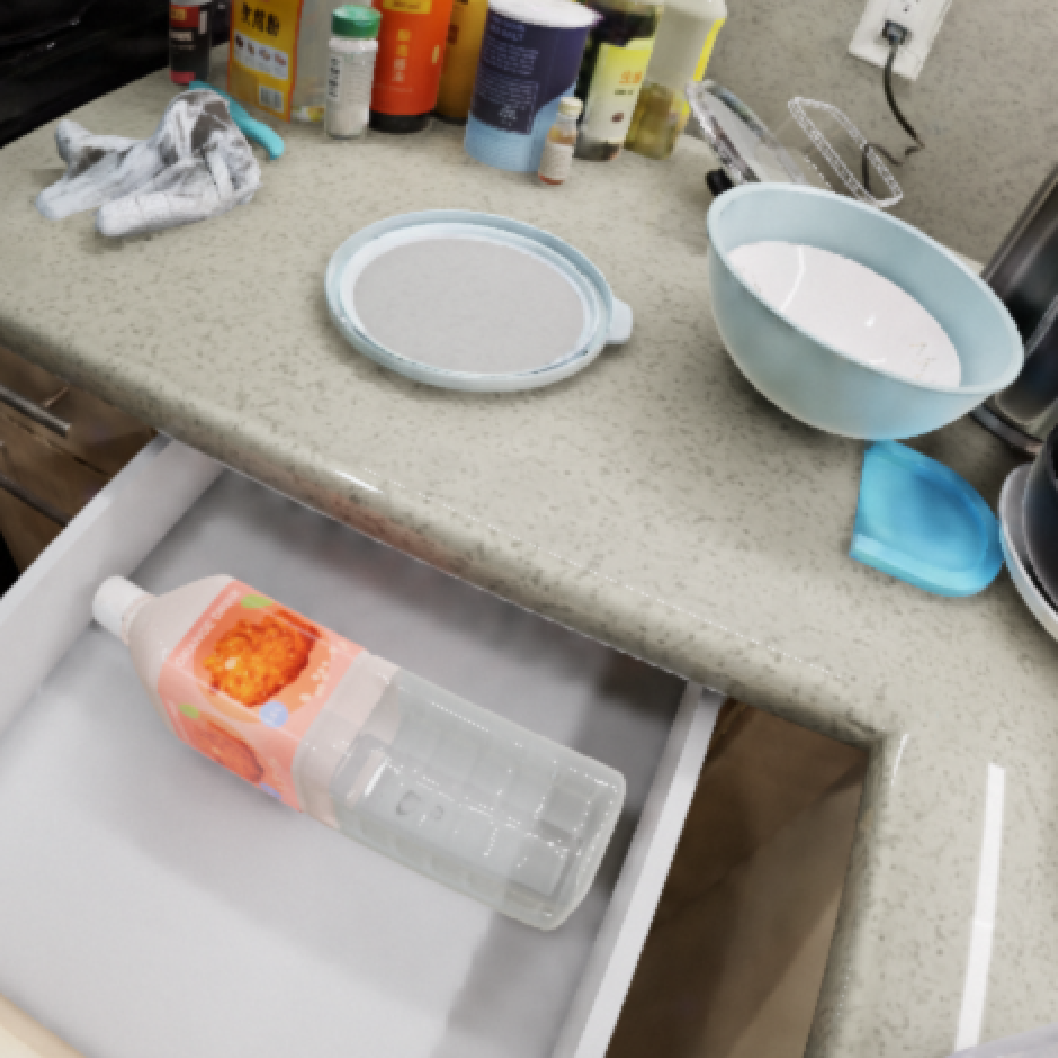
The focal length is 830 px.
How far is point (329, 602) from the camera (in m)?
0.494
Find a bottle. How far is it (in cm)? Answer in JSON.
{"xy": [435, 761], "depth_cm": 36.2}
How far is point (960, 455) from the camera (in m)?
0.553
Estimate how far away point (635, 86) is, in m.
0.660
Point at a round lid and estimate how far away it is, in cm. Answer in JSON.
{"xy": [487, 291], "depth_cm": 52.8}
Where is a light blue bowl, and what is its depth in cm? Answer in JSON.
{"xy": [798, 365], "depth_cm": 43.8}
